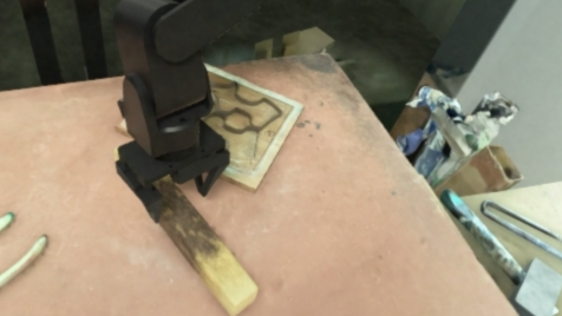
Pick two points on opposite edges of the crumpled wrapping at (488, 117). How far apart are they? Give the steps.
Physical size ≈ 9.9 cm
Endpoints: (473, 131), (509, 100)
Size in pixels = √((509 - 473)² + (131 - 100)²) = 48 px
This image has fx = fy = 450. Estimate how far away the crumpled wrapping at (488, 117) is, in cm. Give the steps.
Distance from the camera = focal length × physical size / size in pixels = 450 × 9.9 / 48 = 92.8 cm
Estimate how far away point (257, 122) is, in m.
0.755
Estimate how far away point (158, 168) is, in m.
0.464
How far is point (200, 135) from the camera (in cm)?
51.1
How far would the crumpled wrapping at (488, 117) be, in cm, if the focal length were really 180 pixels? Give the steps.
Distance from the camera = focal length × physical size / size in pixels = 180 × 9.9 / 48 = 37.1 cm
